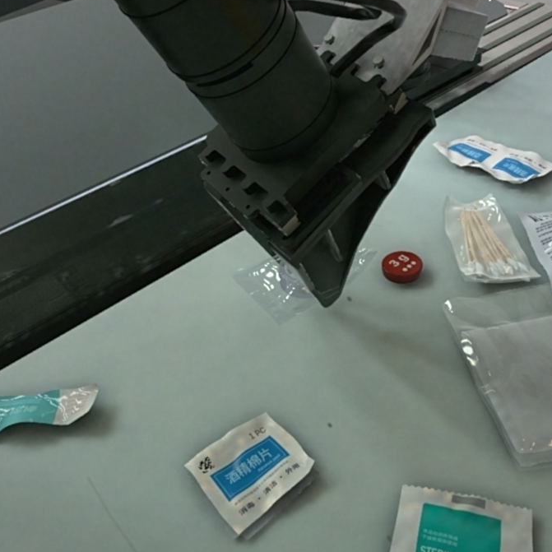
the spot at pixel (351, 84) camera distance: 0.308 m
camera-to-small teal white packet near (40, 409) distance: 0.363 m
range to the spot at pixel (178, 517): 0.311 m
